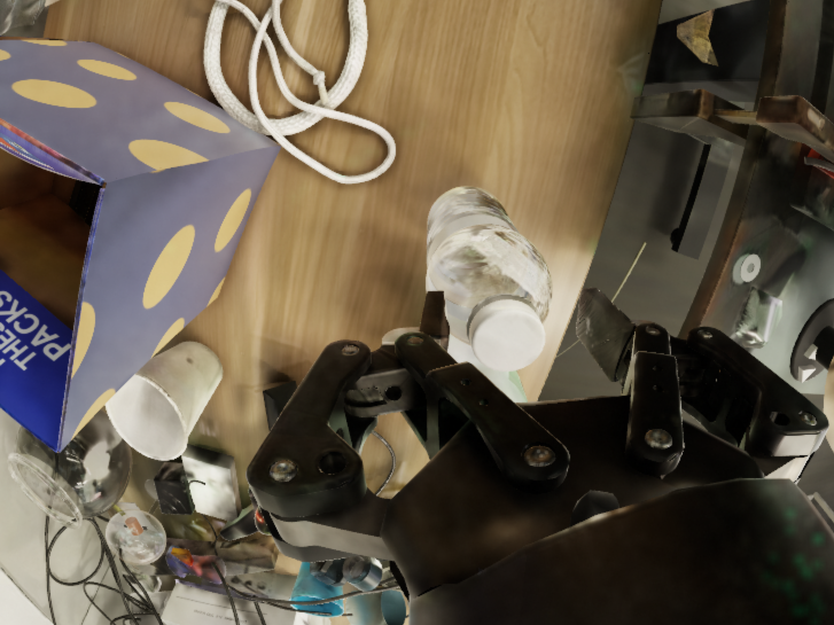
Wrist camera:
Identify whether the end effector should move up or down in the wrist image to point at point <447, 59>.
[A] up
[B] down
A
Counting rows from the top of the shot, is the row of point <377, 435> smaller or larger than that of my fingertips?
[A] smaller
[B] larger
B
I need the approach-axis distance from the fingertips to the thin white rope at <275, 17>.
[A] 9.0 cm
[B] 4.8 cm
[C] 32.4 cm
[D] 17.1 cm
D
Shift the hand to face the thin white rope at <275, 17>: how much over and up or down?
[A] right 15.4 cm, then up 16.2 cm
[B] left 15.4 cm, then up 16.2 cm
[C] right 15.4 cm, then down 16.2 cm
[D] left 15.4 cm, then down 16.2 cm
B
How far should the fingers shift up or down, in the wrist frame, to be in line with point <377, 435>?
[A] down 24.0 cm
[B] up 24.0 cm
A
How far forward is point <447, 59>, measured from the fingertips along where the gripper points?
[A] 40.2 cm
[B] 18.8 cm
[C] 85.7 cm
B
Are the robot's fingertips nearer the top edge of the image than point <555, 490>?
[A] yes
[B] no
A
